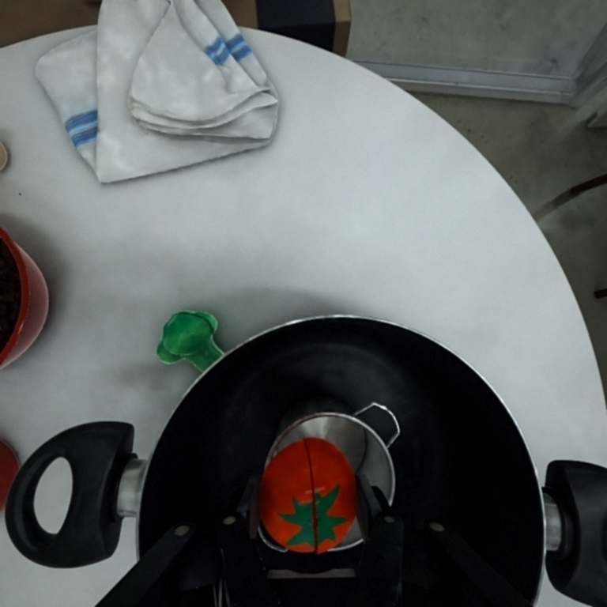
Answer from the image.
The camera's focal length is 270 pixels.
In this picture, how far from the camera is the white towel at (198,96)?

That's 0.268 metres.

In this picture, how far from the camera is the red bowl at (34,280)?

That's 0.236 metres.

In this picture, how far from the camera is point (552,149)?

That's 1.111 metres.

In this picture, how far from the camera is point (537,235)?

That's 0.291 metres.

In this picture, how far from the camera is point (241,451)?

That's 0.265 metres.

